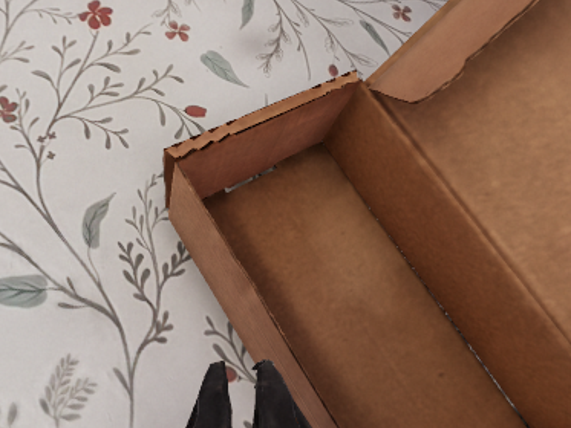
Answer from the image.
Input: How far does the surface at (126, 259) lie from the point of view of this shot?
Output: Somewhere near 184 mm.
Input: Is the surface at (496, 349) at less than 80 mm from the camera? True or false?
Output: false
Input: Give the depth of the surface at (478, 410) relative to the camera.
Output: 197 mm or so.
Input: Need the camera-distance difference: the surface at (355, 256) minus the surface at (481, 175).
Output: Around 41 mm deeper.
Input: Is the surface at (430, 353) nearer to the point the photo was taken from than the surface at (470, 57)? True or false?
Output: false
Input: How far is the surface at (355, 256) located from the surface at (478, 410)?
Output: Around 84 mm.
